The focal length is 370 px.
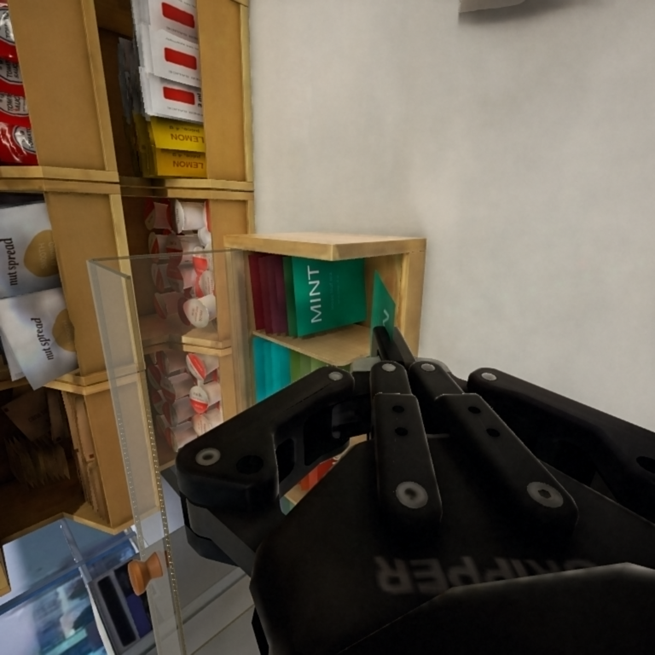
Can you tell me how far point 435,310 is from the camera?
0.888 feet

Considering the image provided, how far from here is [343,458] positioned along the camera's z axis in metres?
0.088

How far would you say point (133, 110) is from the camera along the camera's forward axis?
1.094 feet

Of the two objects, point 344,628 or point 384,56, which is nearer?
point 344,628

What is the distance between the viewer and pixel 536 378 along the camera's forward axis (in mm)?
232

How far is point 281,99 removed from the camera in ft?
1.094

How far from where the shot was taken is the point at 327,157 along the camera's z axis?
0.311 metres

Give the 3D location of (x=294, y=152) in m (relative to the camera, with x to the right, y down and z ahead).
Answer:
(-0.030, -0.160, 0.336)

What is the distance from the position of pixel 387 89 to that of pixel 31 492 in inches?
20.96

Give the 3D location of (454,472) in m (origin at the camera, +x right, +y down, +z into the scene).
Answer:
(0.029, 0.033, 0.083)

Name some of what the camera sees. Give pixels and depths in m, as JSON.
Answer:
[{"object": "tea bag", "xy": [384, 313], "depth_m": 0.163}, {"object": "lemon juice sachet", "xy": [182, 159], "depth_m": 0.352}]

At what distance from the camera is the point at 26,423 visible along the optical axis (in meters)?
0.387

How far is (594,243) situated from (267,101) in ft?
0.987

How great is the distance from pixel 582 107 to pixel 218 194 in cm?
29.3

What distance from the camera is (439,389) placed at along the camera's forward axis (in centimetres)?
11.1

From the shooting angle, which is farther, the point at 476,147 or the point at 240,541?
the point at 476,147

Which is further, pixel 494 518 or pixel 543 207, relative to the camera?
pixel 543 207

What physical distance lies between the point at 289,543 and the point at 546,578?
0.138 ft
